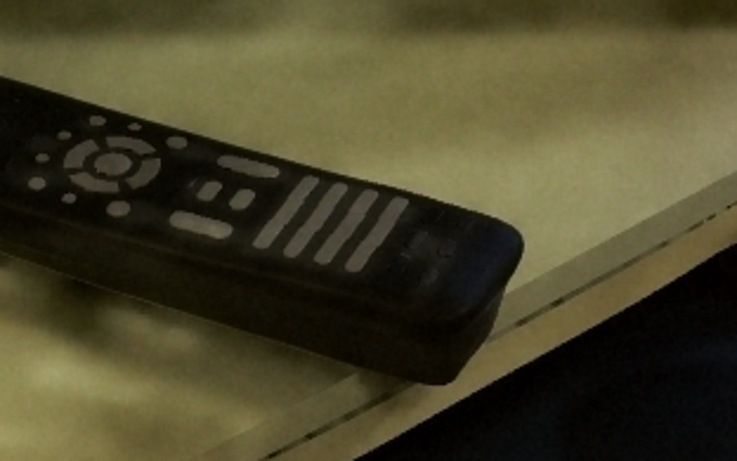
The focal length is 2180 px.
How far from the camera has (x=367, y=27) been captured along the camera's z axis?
27.99 inches

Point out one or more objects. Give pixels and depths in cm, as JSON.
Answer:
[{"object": "black remote", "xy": [209, 258], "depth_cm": 56.6}]

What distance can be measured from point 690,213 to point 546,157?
0.04 metres

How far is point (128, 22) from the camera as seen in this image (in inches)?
27.71

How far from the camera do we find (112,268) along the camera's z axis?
57.7 centimetres

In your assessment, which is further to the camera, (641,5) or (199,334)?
(641,5)

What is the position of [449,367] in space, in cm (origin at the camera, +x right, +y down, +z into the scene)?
(2.1, 3.5, 56.5)

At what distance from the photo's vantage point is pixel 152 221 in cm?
57.6

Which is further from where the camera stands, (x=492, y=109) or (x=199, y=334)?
(x=492, y=109)

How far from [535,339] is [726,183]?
0.08 metres

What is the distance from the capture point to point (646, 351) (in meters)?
0.73

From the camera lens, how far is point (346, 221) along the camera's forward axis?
0.57 meters

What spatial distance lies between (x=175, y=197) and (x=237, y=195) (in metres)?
0.02

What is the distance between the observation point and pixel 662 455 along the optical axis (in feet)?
2.25

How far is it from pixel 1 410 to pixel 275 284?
7.8cm

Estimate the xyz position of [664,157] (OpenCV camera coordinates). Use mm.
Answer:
(88, -22, 663)

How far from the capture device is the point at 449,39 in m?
0.71

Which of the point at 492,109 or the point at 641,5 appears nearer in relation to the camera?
the point at 492,109
